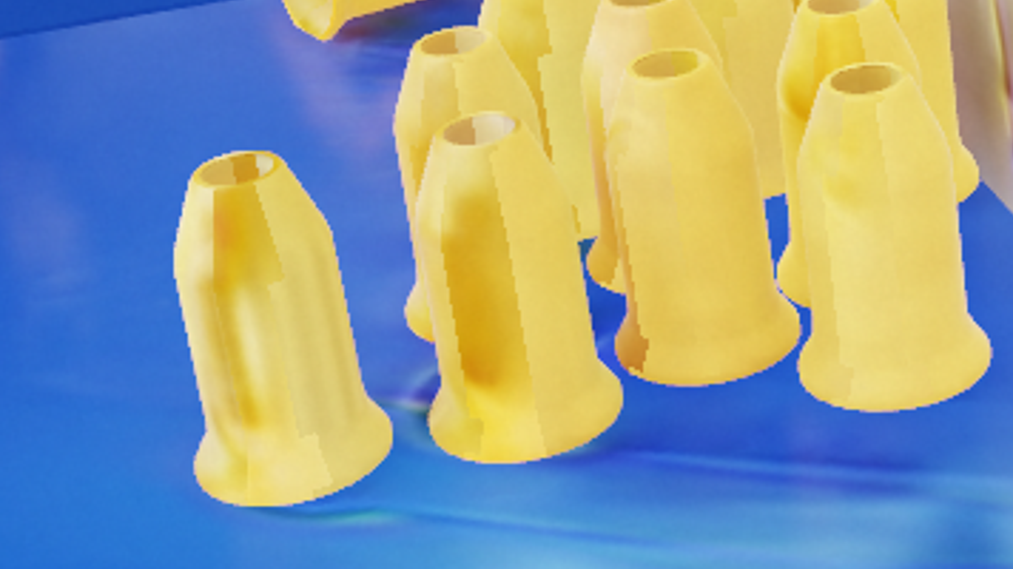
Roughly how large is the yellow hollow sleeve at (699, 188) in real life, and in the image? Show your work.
Real size ≈ 5.9 cm
Opposite edges: (693, 48), (709, 383)
Apparent size = sqrt((709 - 693)^2 + (383 - 48)^2) = 335 px
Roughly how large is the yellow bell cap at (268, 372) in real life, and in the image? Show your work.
Real size ≈ 5.9 cm
Opposite edges: (204, 163), (308, 500)
Apparent size = sqrt((308 - 204)^2 + (500 - 163)^2) = 353 px
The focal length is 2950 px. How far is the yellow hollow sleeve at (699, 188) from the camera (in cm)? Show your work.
Distance = focal length * real size / apparent size = 2950 * 5.9 / 335 = 52.0 cm
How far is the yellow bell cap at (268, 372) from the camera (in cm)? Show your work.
Distance = focal length * real size / apparent size = 2950 * 5.9 / 353 = 49.3 cm
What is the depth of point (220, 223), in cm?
48.2
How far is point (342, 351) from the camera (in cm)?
49.7
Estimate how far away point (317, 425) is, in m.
0.49
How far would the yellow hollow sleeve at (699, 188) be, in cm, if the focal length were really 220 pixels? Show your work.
Distance = focal length * real size / apparent size = 220 * 5.9 / 335 = 3.9 cm
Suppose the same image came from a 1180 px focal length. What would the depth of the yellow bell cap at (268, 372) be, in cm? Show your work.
Distance = focal length * real size / apparent size = 1180 * 5.9 / 353 = 19.7 cm
